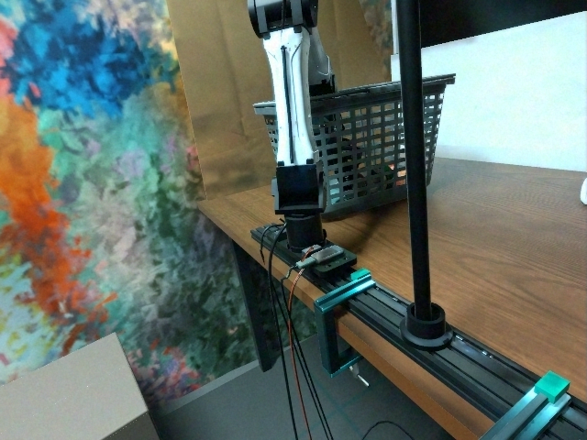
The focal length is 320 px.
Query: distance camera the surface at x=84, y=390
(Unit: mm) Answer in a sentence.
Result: Relative to the camera, the surface at x=84, y=390 sits at a depth of 814 mm.
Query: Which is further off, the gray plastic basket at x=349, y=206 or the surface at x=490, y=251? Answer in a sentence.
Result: Between the gray plastic basket at x=349, y=206 and the surface at x=490, y=251, the object deeper in the scene is the gray plastic basket at x=349, y=206.
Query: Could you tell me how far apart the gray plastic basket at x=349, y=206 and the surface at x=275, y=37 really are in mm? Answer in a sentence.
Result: Going straight from the gray plastic basket at x=349, y=206 to the surface at x=275, y=37 covers 402 mm.
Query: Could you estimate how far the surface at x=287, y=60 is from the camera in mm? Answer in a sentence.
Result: The depth of the surface at x=287, y=60 is 476 mm.
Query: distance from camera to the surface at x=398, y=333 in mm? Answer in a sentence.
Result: Along the camera's viewing axis, the surface at x=398, y=333 is 376 mm out.
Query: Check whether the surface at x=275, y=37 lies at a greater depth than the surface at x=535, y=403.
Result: yes
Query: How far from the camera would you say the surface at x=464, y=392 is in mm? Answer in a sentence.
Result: Looking through the camera, the surface at x=464, y=392 is about 310 mm away.
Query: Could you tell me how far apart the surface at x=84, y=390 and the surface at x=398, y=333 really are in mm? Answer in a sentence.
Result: Measured point to point, the surface at x=84, y=390 and the surface at x=398, y=333 are 834 mm apart.
